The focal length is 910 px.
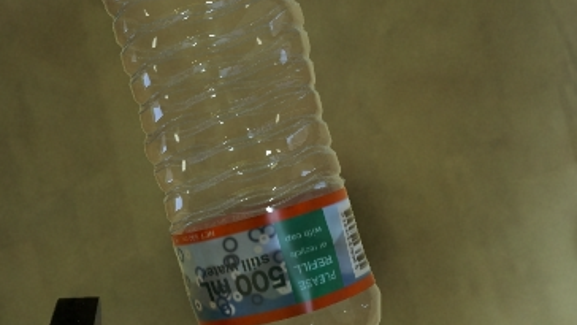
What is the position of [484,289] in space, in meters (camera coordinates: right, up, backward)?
(0.072, -0.047, -0.335)

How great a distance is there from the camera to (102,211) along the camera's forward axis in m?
0.369

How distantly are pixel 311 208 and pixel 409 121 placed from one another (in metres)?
0.064

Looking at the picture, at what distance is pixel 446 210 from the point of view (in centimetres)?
33.7

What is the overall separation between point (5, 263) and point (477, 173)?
19.8 cm

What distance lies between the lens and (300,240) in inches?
11.56

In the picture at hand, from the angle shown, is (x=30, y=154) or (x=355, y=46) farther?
(x=30, y=154)

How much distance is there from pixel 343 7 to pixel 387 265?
0.321 ft

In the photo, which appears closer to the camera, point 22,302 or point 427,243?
point 427,243

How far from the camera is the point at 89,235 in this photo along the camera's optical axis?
371mm

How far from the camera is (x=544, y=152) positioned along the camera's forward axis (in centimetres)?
32.8

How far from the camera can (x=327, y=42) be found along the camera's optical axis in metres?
0.344

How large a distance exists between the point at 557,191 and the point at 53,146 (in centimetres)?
19.8

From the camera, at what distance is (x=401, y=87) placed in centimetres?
33.9

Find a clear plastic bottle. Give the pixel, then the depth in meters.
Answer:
(303, 308), 0.292 meters

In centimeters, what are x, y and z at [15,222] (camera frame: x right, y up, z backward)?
(-11.5, -2.5, -37.8)

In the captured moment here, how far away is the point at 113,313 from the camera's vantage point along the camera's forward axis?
0.370 m
